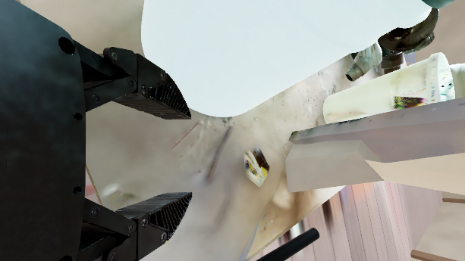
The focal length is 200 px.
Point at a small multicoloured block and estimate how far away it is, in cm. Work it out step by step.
Position in the image: (259, 172)
Opposite edges: (247, 150), (263, 181)
Size in pixels = √((263 − 247)² + (181 − 150)²) = 35 px
Real size ≈ 5.0 cm
Distance = focal length × real size / size in pixels = 200 × 5.0 / 35 = 28.6 cm
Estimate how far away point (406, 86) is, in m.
0.27
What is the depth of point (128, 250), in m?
0.10
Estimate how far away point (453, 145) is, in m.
0.17
